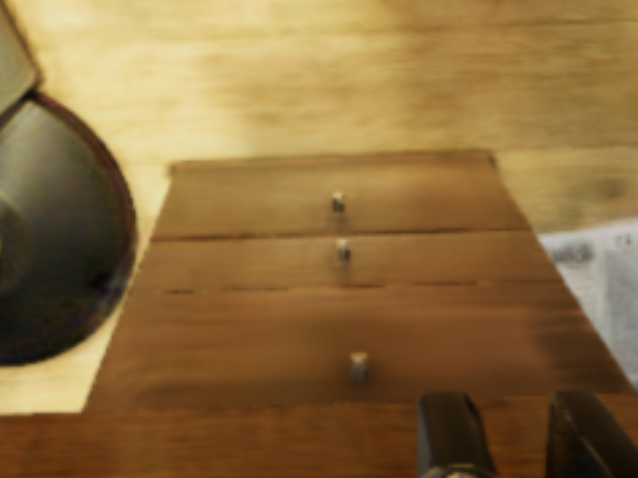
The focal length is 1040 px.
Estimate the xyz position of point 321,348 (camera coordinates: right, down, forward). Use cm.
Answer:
(0.1, 7.8, 72.5)

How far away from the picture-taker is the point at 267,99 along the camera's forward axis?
1183 mm

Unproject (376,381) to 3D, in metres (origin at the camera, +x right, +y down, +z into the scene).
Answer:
(0.037, 0.094, 0.675)

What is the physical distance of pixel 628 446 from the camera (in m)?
0.14

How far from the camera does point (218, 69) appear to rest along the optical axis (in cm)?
117.0

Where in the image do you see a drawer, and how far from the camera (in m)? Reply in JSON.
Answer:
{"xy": [430, 180], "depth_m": 1.105}

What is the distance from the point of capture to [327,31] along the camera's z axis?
1.16 meters

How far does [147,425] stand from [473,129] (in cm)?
102.1

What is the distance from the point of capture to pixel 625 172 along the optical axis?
122.1 centimetres

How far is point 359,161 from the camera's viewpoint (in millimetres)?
1182

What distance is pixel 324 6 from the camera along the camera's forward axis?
3.779ft

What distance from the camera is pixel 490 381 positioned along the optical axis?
672mm
